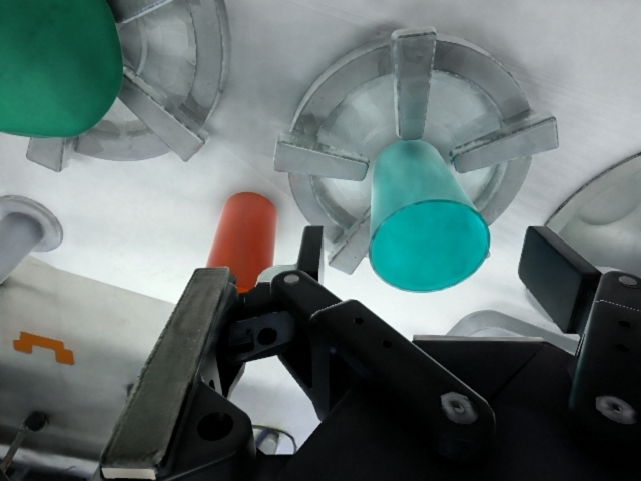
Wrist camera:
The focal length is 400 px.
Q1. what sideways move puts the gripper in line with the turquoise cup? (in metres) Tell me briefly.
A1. Looks like 0.015 m to the right.

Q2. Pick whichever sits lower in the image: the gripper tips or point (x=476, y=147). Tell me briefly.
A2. In the image, the gripper tips appear lower than point (x=476, y=147).

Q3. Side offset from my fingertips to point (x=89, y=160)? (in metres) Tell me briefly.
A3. 0.178 m to the left, more or less.

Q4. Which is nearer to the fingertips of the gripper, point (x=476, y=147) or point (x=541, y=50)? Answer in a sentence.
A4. That would be point (x=476, y=147).

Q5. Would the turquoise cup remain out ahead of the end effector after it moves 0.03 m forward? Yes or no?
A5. yes

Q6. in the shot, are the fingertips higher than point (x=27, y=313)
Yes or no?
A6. Yes.

